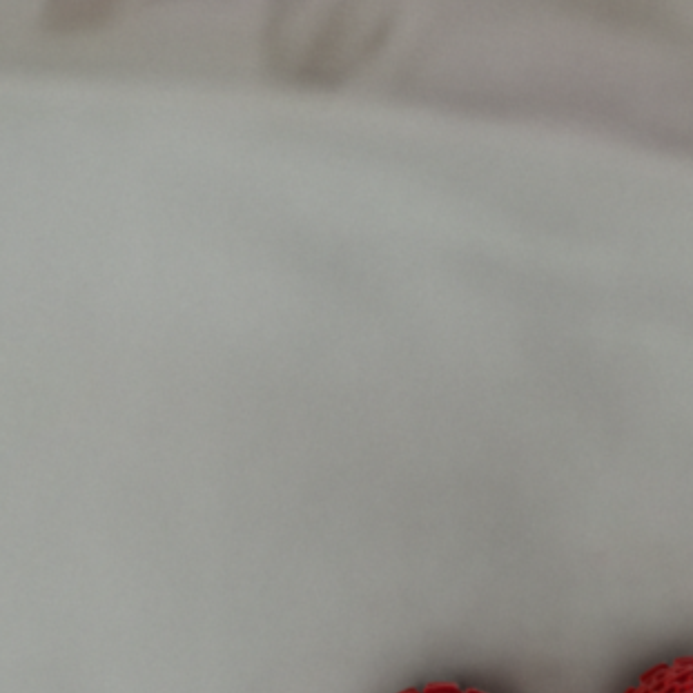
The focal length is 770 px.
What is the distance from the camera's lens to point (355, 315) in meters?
0.203

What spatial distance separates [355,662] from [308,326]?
0.289ft

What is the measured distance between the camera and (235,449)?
199mm

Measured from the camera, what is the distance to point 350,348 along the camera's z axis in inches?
7.92

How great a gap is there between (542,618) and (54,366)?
0.493ft

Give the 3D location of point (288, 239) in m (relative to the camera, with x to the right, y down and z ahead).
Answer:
(-0.016, -0.029, 0.209)

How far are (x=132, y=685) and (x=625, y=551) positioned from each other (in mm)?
137

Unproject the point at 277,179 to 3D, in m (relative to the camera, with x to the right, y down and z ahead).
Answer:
(-0.020, -0.047, 0.213)

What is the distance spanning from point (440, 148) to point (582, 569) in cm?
12.0

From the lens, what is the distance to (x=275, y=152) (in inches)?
8.48

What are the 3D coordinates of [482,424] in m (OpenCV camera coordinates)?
(0.035, 0.020, 0.193)

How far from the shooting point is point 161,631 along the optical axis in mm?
192

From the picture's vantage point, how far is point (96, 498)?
0.660 feet

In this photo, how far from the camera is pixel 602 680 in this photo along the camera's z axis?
0.176 meters

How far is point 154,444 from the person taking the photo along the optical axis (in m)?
0.202

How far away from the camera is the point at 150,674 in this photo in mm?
190

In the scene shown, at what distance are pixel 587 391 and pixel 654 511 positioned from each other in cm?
3.6
